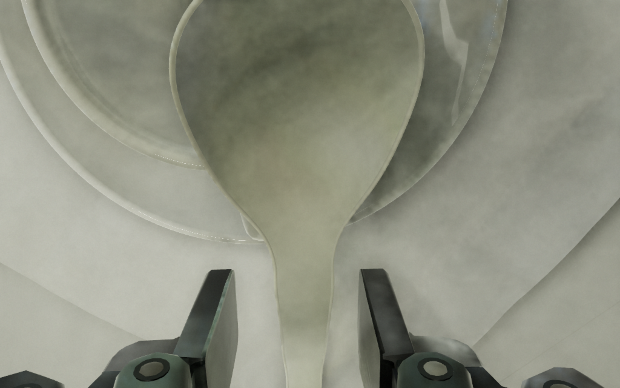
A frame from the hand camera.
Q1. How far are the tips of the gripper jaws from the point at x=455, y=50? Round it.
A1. 3 in.

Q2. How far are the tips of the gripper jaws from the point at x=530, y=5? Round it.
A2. 4 in.

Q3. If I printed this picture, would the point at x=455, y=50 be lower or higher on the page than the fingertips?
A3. Higher.

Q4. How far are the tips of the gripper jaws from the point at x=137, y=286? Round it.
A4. 2 in.

